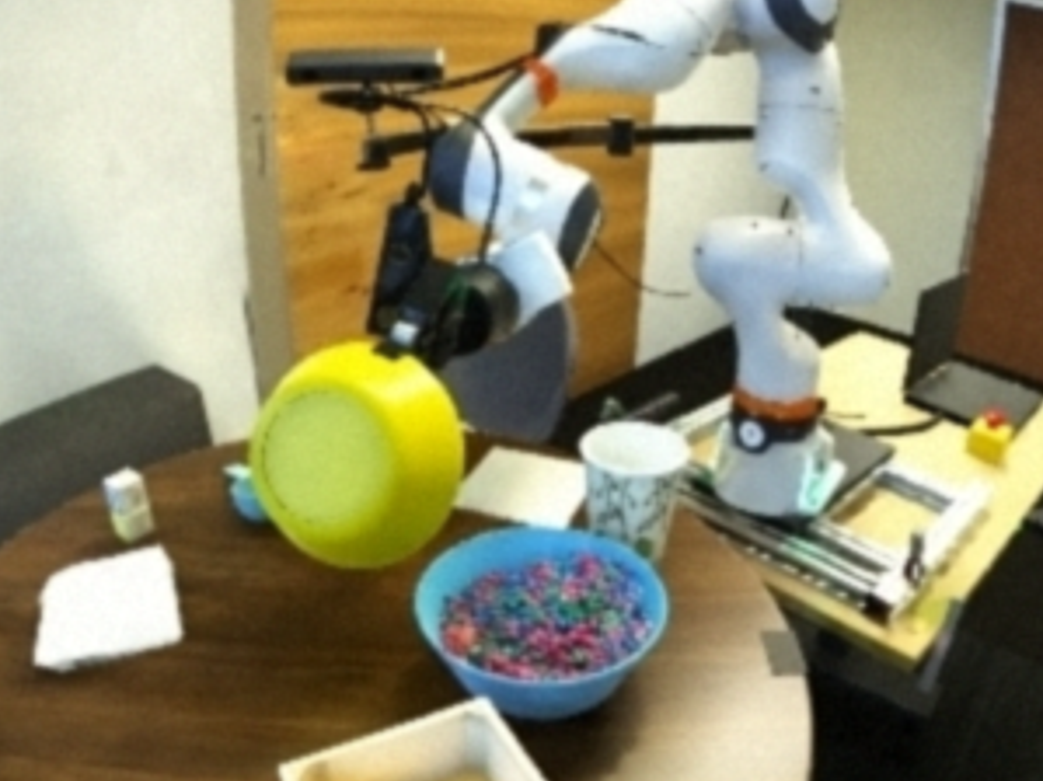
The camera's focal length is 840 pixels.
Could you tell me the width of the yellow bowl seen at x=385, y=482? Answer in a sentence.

It's about 158 mm across.

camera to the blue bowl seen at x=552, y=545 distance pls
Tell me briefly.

Depth: 650 mm.

